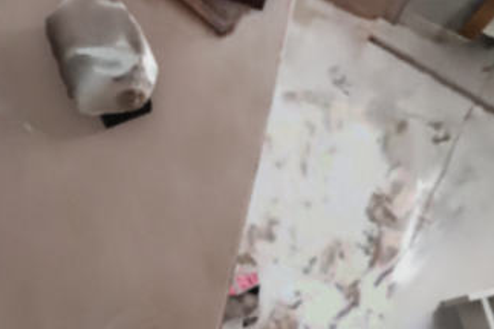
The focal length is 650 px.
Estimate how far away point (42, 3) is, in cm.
75.7
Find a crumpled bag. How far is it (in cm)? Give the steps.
Position in the image: (92, 29)
Endpoints: (58, 68), (142, 31)
Span in pixels = √((142 − 58)² + (68 − 31)²) = 92 px
Actual span ≈ 10.2 cm
Distance = focal length × actual span / span in pixels = 650 × 10.2 / 92 = 72.1 cm
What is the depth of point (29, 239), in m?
0.651
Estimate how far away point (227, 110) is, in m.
0.742
